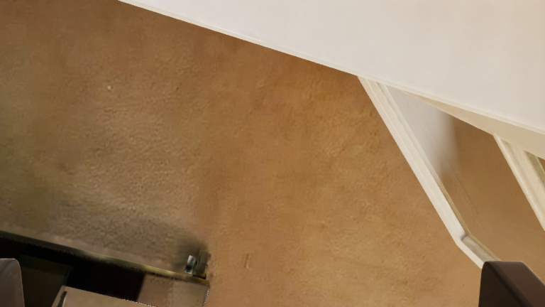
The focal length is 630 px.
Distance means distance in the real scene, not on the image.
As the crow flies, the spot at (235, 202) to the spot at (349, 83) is 1 foot.
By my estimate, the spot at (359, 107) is 4 feet from the camera.
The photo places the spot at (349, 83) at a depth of 4 feet.
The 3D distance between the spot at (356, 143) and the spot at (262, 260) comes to 1 foot.
